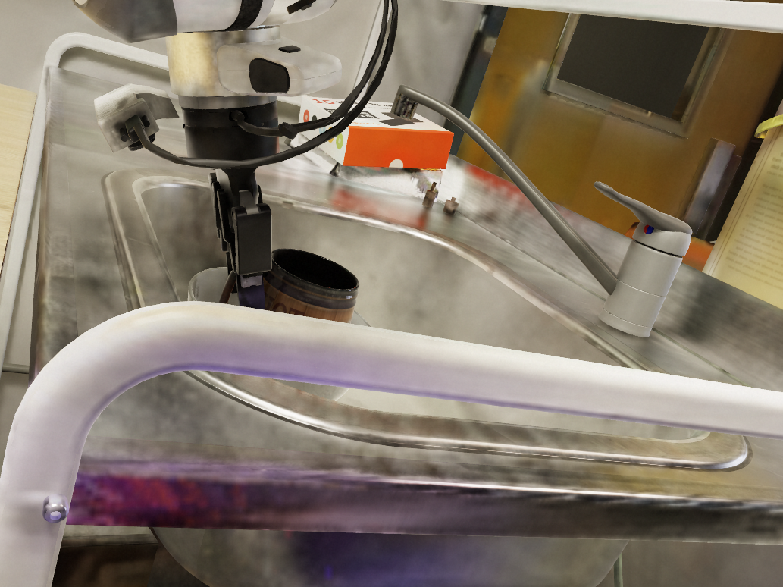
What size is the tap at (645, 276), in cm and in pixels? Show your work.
Physical size ≈ 9.1 cm
Edges: (622, 331), (665, 231)
Size in the image = sqrt((665 - 622)^2 + (331 - 231)^2) = 109 px
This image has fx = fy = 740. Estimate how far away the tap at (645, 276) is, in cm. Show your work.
Depth = focal length * physical size / size in the image = 740 * 9.1 / 109 = 61.8 cm
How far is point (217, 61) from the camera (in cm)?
52.8
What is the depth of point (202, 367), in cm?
23.5
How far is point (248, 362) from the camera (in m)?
0.24
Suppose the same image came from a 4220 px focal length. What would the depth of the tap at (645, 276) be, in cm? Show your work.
Depth = focal length * physical size / size in the image = 4220 * 9.1 / 109 = 352.3 cm
